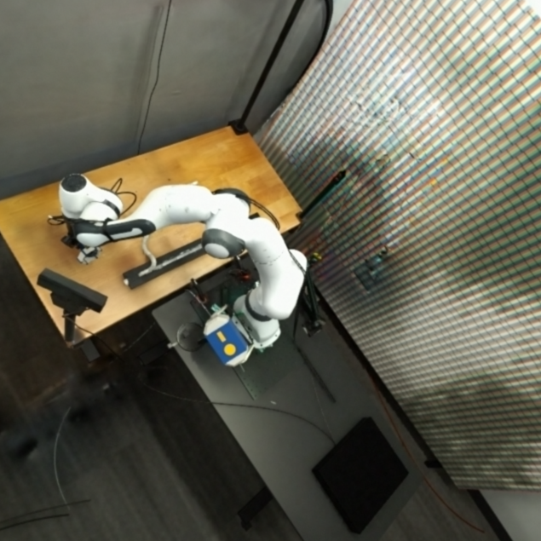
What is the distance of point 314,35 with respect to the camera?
197.1 centimetres

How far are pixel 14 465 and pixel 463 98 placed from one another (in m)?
2.41

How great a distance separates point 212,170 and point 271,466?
4.187 feet

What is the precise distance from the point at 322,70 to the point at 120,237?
1313 mm

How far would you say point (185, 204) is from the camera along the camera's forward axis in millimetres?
1102

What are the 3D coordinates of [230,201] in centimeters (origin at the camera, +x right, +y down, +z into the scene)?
(-11.2, -19.2, 116.1)

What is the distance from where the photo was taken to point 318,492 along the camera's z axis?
1.57m

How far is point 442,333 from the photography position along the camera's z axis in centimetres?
211.1

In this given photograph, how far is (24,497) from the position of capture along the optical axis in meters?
1.81

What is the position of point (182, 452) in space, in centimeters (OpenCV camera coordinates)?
(-44.9, 93.1, 212.5)

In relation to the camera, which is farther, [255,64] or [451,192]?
[255,64]

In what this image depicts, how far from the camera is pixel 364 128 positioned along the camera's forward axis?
1922mm

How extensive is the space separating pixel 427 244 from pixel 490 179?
41.4 cm

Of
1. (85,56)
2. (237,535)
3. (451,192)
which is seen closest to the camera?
(85,56)

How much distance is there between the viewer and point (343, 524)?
5.150 ft

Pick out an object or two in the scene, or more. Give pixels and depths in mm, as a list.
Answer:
- black channel strip [169, 265]: 1660 mm

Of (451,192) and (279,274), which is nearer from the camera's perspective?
(279,274)

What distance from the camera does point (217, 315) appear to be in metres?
1.44
